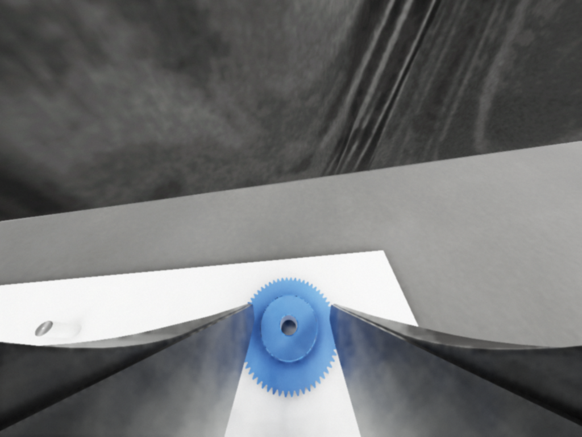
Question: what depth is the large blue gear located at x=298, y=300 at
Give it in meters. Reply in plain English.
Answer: The camera sees the large blue gear located at x=298, y=300 at a depth of 0.11 m.

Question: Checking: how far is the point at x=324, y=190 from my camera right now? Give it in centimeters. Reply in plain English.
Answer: Relative to the camera, the point at x=324, y=190 sits at a depth of 21 cm.

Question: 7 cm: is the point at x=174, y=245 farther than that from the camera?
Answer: yep

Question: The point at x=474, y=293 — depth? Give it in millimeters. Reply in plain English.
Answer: Measured from the camera, the point at x=474, y=293 is 138 mm away.

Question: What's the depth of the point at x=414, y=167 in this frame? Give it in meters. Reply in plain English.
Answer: The point at x=414, y=167 appears at a camera distance of 0.24 m.

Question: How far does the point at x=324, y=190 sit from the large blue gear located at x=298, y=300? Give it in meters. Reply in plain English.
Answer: Straight-line distance, the large blue gear located at x=298, y=300 to the point at x=324, y=190: 0.13 m.

